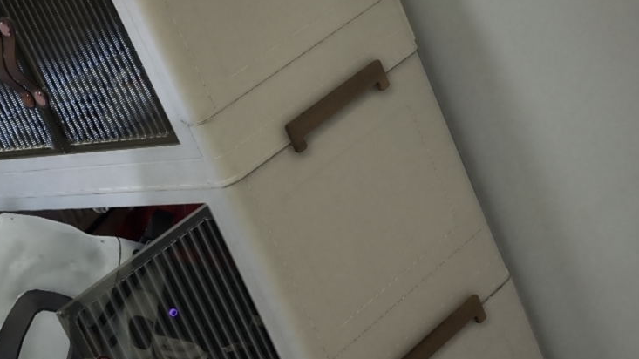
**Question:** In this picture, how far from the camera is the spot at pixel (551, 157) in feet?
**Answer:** 5.0 ft

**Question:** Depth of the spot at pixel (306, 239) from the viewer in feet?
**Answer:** 4.7 ft

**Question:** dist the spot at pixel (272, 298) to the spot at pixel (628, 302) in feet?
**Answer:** 1.2 ft

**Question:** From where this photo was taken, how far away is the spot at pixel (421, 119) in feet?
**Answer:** 5.1 ft

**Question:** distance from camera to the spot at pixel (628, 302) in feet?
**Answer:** 5.1 ft

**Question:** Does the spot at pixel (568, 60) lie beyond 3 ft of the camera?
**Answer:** yes

